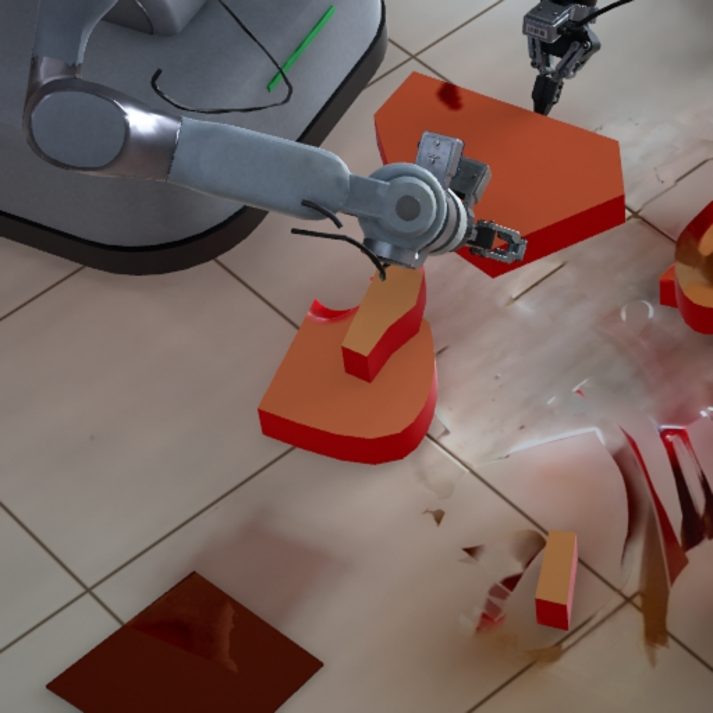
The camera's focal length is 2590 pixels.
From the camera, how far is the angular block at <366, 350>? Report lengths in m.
2.93
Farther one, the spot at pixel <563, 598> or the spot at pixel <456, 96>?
spot at pixel <456, 96>
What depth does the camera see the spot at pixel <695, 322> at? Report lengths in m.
2.95
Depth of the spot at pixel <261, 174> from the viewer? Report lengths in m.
2.65
